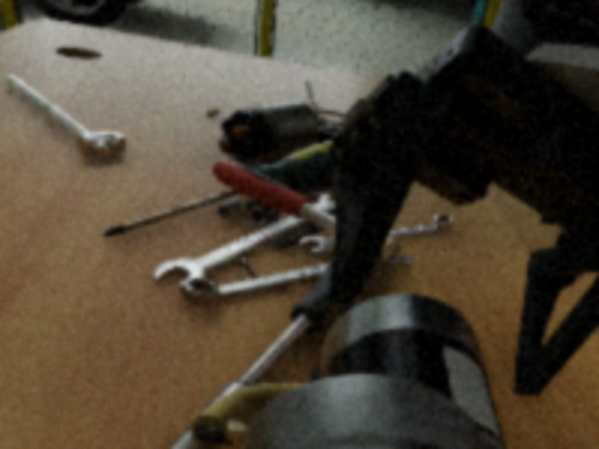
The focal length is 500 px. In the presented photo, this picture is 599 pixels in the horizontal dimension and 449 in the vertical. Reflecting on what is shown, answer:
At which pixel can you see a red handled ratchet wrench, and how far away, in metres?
[259, 184], 0.360 metres

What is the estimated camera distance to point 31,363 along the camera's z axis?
0.769ft

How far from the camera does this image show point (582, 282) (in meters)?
0.356

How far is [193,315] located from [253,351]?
4.2 cm

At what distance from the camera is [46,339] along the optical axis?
0.817ft

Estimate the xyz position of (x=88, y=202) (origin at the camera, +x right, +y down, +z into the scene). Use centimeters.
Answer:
(-13.9, -0.6, 37.5)

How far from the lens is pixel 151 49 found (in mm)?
790

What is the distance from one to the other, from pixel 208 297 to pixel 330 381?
0.202 meters

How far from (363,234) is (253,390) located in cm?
7.5

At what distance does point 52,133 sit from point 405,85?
39.1 cm

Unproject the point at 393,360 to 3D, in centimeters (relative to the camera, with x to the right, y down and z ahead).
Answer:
(3.3, 4.8, 16.0)

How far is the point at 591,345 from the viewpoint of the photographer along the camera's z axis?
0.286 meters

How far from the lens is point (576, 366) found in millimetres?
266

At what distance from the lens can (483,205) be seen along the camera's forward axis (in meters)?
0.465

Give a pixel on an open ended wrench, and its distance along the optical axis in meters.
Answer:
(232, 252), 0.327 meters

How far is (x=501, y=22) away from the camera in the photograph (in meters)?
0.213
